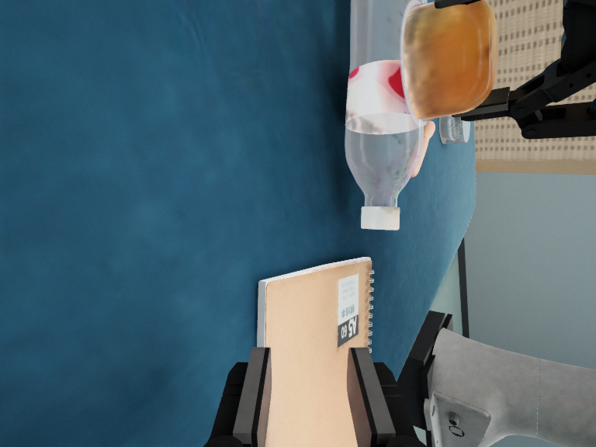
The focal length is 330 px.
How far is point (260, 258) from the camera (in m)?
0.206
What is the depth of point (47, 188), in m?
0.117
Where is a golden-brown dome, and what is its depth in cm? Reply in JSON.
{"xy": [452, 36], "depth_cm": 20.2}
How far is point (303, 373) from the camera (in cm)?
23.5
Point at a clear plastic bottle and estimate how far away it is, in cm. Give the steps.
Location: (372, 216)
Edge pixels: (361, 218), (399, 218)
Span in pixels = 399 - 361 = 38 px
Physical span ≈ 3.0 cm
Distance from the camera = focal length · physical span / span in pixels = 330 · 3.0 / 38 = 26.1 cm
